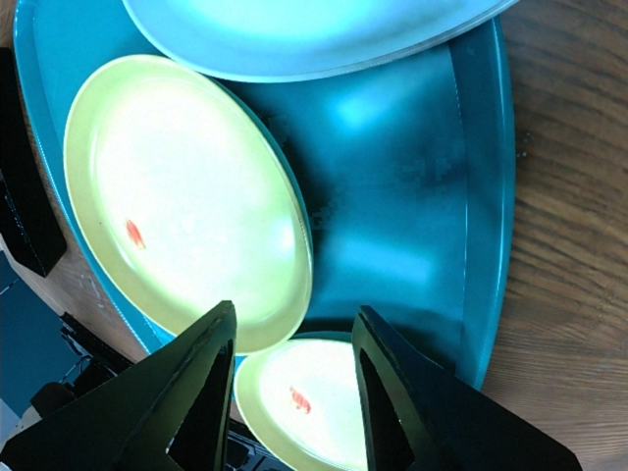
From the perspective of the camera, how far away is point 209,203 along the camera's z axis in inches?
5.77

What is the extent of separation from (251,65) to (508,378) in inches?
8.64

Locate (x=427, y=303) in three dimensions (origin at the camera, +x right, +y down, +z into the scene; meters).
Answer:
(0.056, 0.034, 0.139)

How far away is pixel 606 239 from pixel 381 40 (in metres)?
0.131

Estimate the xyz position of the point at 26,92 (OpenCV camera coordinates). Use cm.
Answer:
(-23.3, -11.6, 14.4)

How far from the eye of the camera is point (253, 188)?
13.3 centimetres

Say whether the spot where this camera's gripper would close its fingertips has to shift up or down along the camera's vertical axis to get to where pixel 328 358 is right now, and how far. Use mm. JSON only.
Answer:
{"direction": "down", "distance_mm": 49}

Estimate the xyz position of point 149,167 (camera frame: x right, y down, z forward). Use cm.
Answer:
(-9.2, -3.8, 14.8)

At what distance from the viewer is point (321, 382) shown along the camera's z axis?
18.7cm

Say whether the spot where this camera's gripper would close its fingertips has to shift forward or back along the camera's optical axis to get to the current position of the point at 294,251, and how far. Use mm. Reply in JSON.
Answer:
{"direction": "forward", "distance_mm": 45}

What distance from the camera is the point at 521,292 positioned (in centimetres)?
12.1

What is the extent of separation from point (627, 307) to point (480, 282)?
109 millimetres

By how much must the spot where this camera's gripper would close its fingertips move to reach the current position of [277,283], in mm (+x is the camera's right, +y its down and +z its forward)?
(-13, -2, 60)

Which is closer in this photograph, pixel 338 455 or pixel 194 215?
pixel 194 215

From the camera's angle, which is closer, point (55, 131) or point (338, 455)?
point (55, 131)

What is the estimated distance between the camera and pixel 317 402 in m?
0.196

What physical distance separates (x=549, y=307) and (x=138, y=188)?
241mm

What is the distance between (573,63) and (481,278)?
0.096m

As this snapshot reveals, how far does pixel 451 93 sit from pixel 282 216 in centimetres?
8.8

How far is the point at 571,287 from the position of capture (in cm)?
11.0

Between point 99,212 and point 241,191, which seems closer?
point 241,191

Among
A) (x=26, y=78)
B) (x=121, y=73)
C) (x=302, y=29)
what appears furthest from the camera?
(x=26, y=78)

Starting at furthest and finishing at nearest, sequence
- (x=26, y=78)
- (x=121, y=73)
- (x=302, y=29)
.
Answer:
1. (x=26, y=78)
2. (x=121, y=73)
3. (x=302, y=29)

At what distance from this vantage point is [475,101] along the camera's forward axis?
0.083 m

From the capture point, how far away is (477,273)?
0.114 metres

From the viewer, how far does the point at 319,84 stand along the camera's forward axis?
104mm

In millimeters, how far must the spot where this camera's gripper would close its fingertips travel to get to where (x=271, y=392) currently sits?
153
